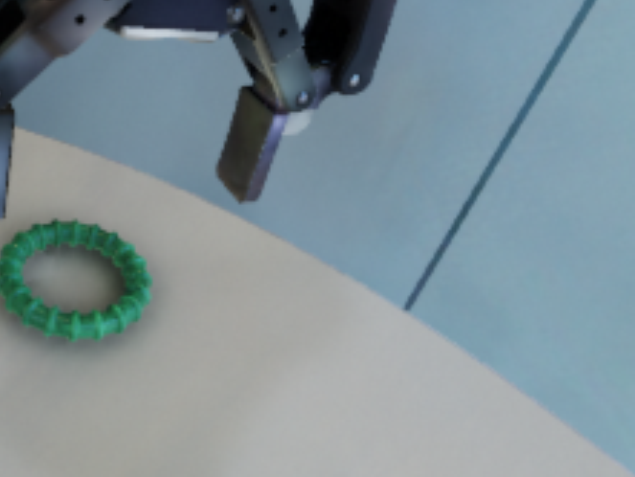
farther from camera: the surface at (331, 73) or the surface at (464, 464)? -> The surface at (464, 464)
Is the green ring @ (107, 320) in front of the surface at (291, 21), as seen from the camera? Yes or no? -> No
distance camera the surface at (56, 415)
Answer in centimeters. -> 19.7 centimeters
